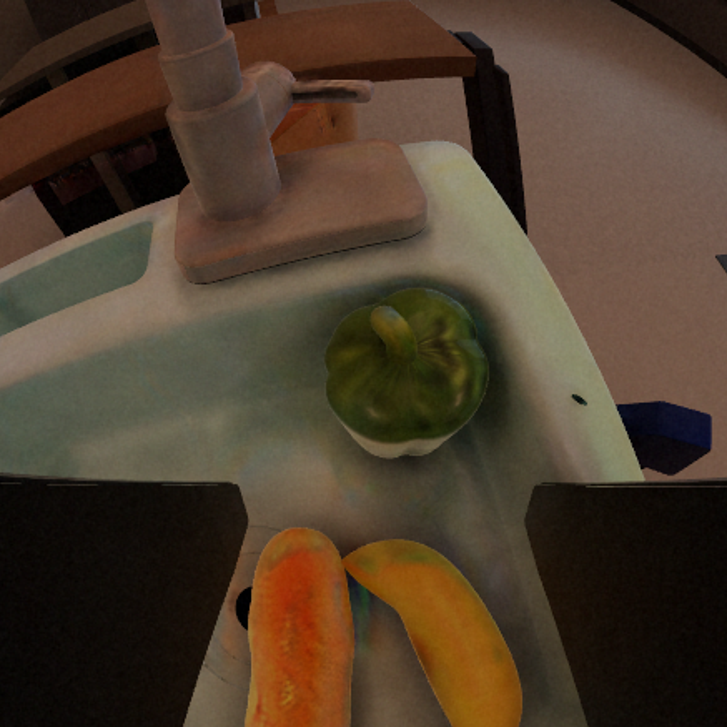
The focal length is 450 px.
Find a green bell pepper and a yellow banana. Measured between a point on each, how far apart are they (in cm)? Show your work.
Green bell pepper: pixel (416, 363), depth ≈ 11.7 cm
Yellow banana: pixel (453, 664), depth ≈ 11.2 cm
Difference in the image plane ≈ 8.7 cm
Depth difference = 11.7 − 11.2 = 0.5 cm
Total distance = √(difference in the image plane² + depth difference²) = √(8.7² + 0.5²) = 8.7 cm
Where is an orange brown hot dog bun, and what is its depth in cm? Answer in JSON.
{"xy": [308, 621], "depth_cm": 12.1}
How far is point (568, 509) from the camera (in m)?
0.069
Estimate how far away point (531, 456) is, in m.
0.118
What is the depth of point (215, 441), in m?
0.169
